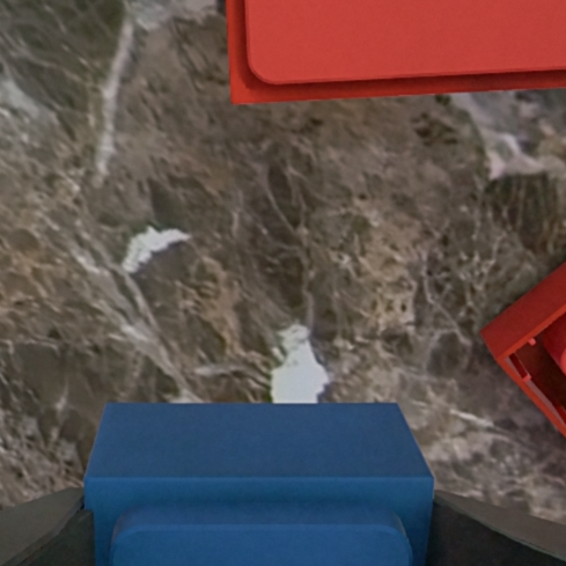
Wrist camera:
<question>Estimate depth: the surface at <215, 42>. Give it in centimeters. A rough figure will do.</question>
<answer>Looks like 22 centimetres.</answer>
<question>Quick sanity check: the surface at <65, 406> more than 50 centimetres out from the camera? (Y/N)</question>
<answer>N</answer>
<question>dist the surface at <65, 406> to the surface at <215, 42>? Give it in centimeters. A rough figure will do.</question>
<answer>It comes to 9 centimetres.</answer>
<question>How far is the surface at <76, 60> located from the surface at <367, 149>? Give it in centimeters. A rough figure will do.</question>
<answer>Roughly 7 centimetres in a straight line.</answer>
<question>What distance separates the surface at <267, 4> from the camera? Give it in centimeters. A rough figure will do.</question>
<answer>Around 12 centimetres.</answer>
<question>What is the distance between the camera and the surface at <76, 60>? Give it in centimeters. A rough figure will do.</question>
<answer>Somewhere near 22 centimetres.</answer>
